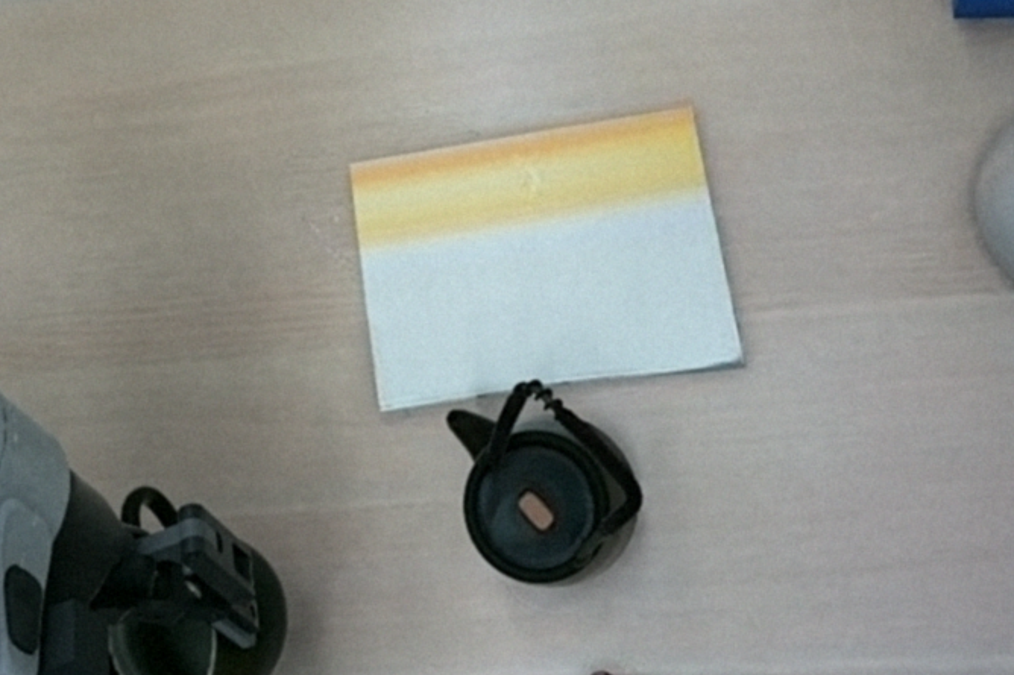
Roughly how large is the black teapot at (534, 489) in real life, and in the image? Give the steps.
Real span ≈ 9.5 cm
Opposite edges: (464, 518), (623, 453)
Span in pixels = √((623 − 464)² + (518 − 453)²) = 172 px
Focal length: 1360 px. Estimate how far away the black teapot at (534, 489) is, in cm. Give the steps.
Depth = focal length × real span ÷ span in pixels = 1360 × 9.5 ÷ 172 = 75.1 cm
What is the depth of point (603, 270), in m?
0.781
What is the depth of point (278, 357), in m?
0.830
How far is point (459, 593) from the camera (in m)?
0.775
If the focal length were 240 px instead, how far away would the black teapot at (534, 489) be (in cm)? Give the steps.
Depth = focal length × real span ÷ span in pixels = 240 × 9.5 ÷ 172 = 13.3 cm
